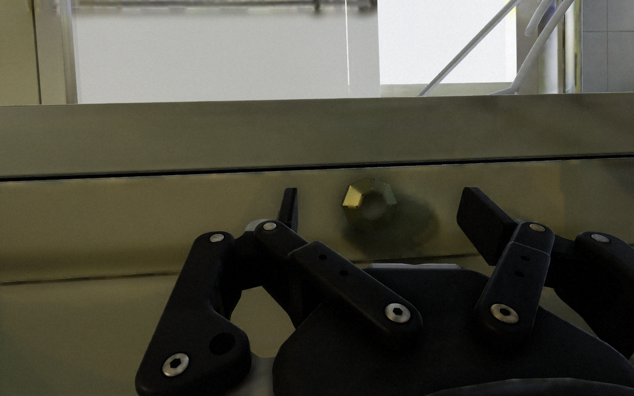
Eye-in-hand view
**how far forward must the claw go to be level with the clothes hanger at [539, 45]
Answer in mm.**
145 mm in the pointing direction.

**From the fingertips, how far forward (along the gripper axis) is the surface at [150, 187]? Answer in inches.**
The surface at [150, 187]: 0.4 in.

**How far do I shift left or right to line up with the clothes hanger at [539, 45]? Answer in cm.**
Best guess: 16.1 cm to the right.

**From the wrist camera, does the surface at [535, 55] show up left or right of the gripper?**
Right.

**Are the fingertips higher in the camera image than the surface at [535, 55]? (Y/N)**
N.

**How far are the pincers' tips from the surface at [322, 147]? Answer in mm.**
44 mm, roughly.

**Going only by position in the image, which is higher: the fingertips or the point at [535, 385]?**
The fingertips are higher in the image.

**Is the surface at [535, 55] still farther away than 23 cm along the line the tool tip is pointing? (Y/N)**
N

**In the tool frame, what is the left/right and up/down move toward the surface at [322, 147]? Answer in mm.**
Move the gripper 29 mm to the left and 17 mm up.

